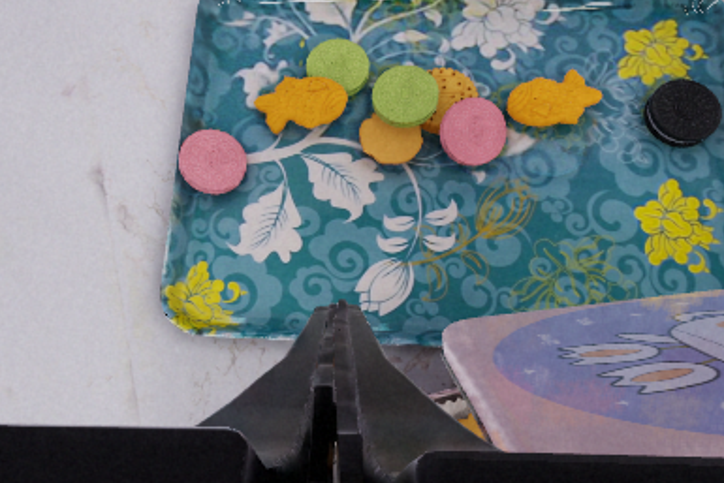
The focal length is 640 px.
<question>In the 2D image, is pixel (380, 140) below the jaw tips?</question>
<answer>No.</answer>
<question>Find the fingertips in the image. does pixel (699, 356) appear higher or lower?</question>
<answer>Lower.</answer>
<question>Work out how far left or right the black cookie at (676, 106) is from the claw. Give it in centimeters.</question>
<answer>23.0 cm right.</answer>
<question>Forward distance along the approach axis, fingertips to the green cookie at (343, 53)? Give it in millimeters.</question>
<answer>314 mm.</answer>
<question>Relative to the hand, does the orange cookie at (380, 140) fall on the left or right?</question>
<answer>Right.</answer>
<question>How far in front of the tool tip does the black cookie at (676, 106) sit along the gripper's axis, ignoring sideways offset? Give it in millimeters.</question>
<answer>271 mm.</answer>
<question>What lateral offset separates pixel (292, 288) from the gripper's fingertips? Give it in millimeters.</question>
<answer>23 mm left.</answer>
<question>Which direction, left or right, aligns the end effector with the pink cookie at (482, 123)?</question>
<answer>Right.</answer>
